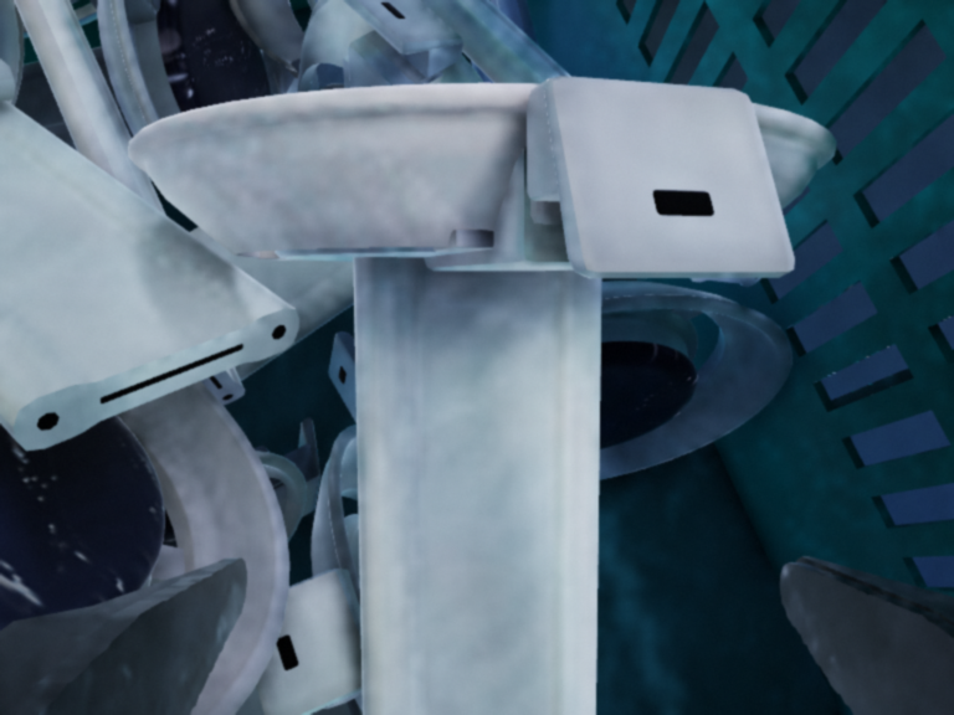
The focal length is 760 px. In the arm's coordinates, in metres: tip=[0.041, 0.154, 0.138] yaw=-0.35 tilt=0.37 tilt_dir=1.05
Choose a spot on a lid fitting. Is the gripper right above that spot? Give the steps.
Lid fitting: at (451, 468)
Going straight down, the gripper lands at: (488, 567)
Error right in the picture ≈ -0.009 m
Error up in the picture ≈ 0.019 m
Picture right, in the arm's axes = (cos(yaw), sin(yaw)) = (cos(-0.35), sin(-0.35)) = (0.939, -0.343)
Picture up, in the arm's axes = (-sin(yaw), cos(yaw)) = (0.343, 0.939)
Move = error right × picture right + error up × picture up = -0.009 × (0.939, -0.343) + 0.019 × (0.343, 0.939) = (-0.002, 0.021) m
New position = tip + move = (0.041, 0.154) + (-0.002, 0.021) = (0.039, 0.175) m
Length of the move = √((-0.002)² + 0.021²) = 0.021 m
Lined up (within 0.02 m)? 0.021 ≥ 0.02, so no
